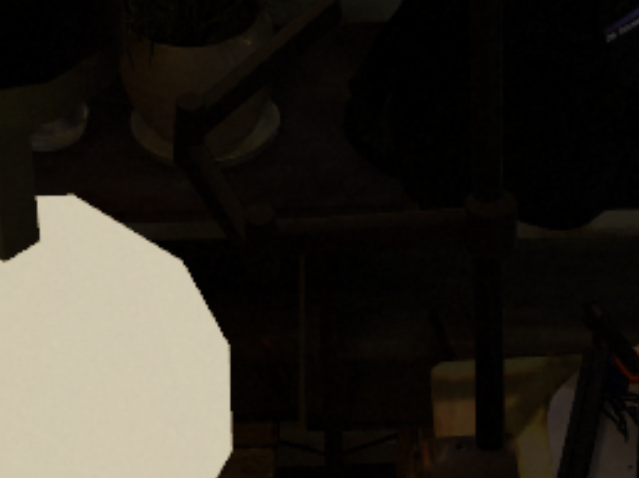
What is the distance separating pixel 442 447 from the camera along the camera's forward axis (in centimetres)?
382.2

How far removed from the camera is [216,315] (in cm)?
468.7

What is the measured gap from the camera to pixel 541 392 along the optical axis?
3895 millimetres

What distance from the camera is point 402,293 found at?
15.546ft

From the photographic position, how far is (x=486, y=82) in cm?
356.1

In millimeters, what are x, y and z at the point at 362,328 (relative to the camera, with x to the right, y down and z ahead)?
(51, 105, 4690)

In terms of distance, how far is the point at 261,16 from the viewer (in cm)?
433.8

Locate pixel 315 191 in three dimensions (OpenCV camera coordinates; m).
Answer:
(-0.004, -0.052, 4.359)

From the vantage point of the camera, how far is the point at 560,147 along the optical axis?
424.0cm

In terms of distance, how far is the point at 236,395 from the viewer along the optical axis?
457.4cm
